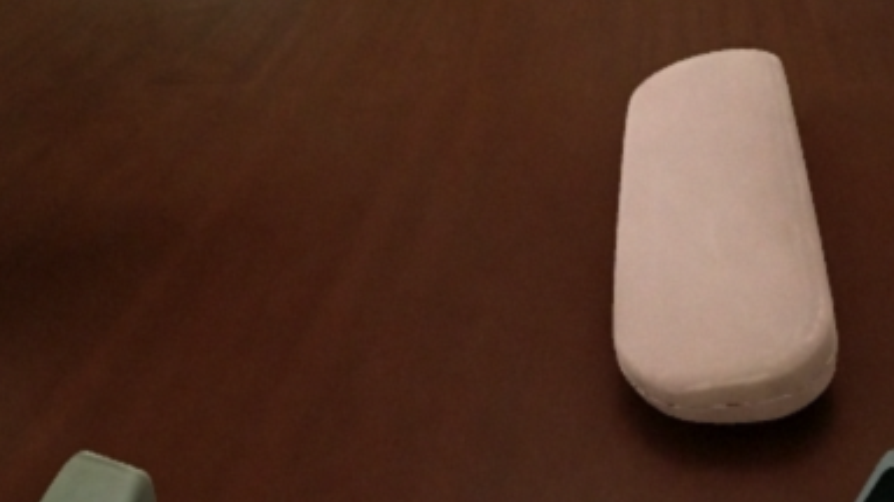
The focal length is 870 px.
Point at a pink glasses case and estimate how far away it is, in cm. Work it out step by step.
Pixel: (734, 208)
Endpoints: (616, 253), (816, 225)
Span in pixels = √((816 − 616)² + (253 − 225)²) = 202 px
Physical span ≈ 5.6 cm
Depth = focal length × physical span / span in pixels = 870 × 5.6 / 202 = 24.1 cm
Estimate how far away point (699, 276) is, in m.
0.224
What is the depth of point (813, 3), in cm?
41.7
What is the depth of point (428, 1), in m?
0.457
